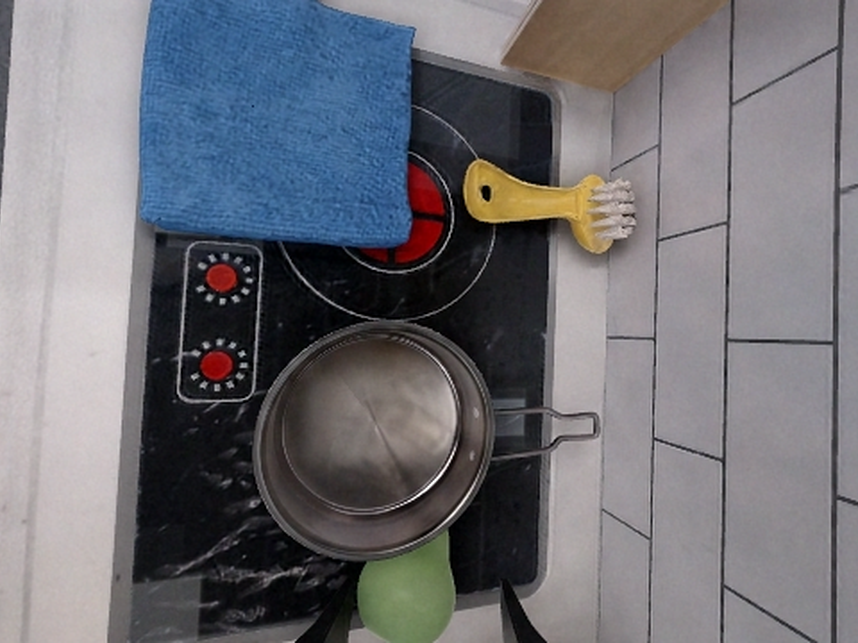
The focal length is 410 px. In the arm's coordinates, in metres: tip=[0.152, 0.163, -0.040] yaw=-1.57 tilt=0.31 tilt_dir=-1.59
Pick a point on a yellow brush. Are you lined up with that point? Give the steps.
Yellow brush: at (526, 202)
Spot straight below the gripper: (414, 560)
Gap right in the image ≈ 0.059 m
Gap up in the image ≈ 0.177 m
Image right, in the arm's axes = (cos(yaw), sin(yaw)) = (cos(-1.57), sin(-1.57)) = (0.001, -1.000)
Image up, in the arm's axes = (-sin(yaw), cos(yaw)) = (1.000, 0.001)
Move = gap right × image right + gap up × image up = 0.059 × (0.001, -1.000) + 0.177 × (1.000, 0.001) = (0.177, -0.059) m
Target = tip + move = (0.152, 0.163) + (0.177, -0.059) = (0.329, 0.104) m
Distance to move = √(0.177² + (-0.059)²) = 0.187 m
Lined up (within 0.02 m)? 0.187 ≥ 0.02, so no
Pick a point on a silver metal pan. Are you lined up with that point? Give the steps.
Silver metal pan: at (394, 474)
Spot straight below the gripper: (414, 560)
Gap right in the image ≈ -0.010 m
Gap up in the image ≈ 0.042 m
Image right, in the arm's axes = (cos(yaw), sin(yaw)) = (cos(-1.57), sin(-1.57)) = (0.001, -1.000)
Image up, in the arm's axes = (-sin(yaw), cos(yaw)) = (1.000, 0.001)
Move = gap right × image right + gap up × image up = -0.010 × (0.001, -1.000) + 0.042 × (1.000, 0.001) = (0.042, 0.010) m
Target = tip + move = (0.152, 0.163) + (0.042, 0.010) = (0.194, 0.173) m
Distance to move = √(0.042² + 0.010²) = 0.043 m
Lined up (within 0.02 m)? 0.043 ≥ 0.02, so no
